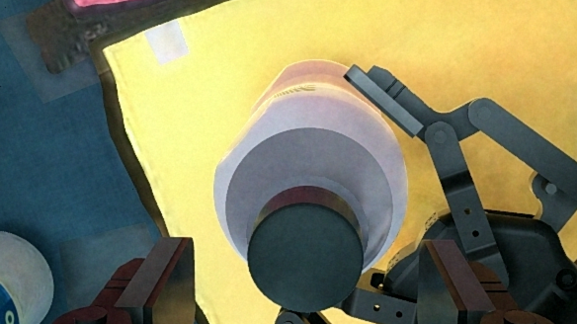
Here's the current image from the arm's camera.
I need to know whether the spot at pixel 525,271 is less than 6.5 centimeters from the hand's fingertips.
=> No
To get my fingers lined up with the spot at pixel 495,29, which way and how far do I move sideways (centimeters)? Leave out the unit. Use signs: + is left.
=> -10
Which way should the end effector shift to line up with the spot at pixel 222,148, left or right?
=> left
From the fingertips, how far forward (along the gripper axis) is the spot at pixel 495,29 (centimeters)? Leave out the unit.
=> 23
Tell me the distance from the viewpoint to the spot at pixel 222,148. Measure in centimeters. Leave out the unit.
=> 38
